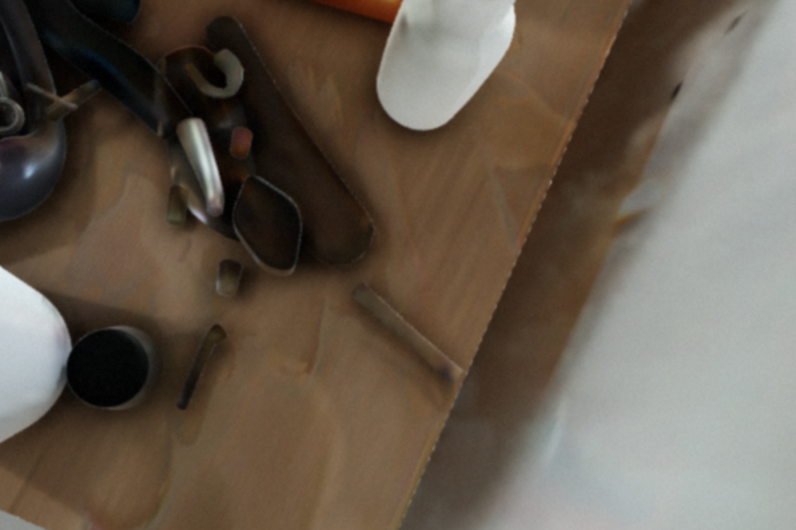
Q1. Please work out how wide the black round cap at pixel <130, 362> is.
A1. 1.2 inches

